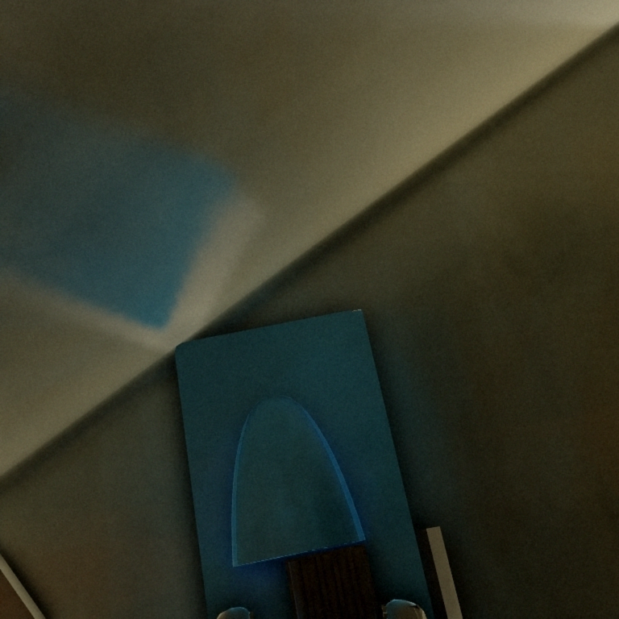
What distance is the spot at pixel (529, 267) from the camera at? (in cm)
14.5 cm
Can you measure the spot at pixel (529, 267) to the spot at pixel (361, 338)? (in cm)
5.0 cm
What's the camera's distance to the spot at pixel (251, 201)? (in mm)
99 mm
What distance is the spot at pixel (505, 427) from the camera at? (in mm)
132 mm
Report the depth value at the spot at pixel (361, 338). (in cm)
11.7 cm
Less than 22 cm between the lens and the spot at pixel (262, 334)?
Yes
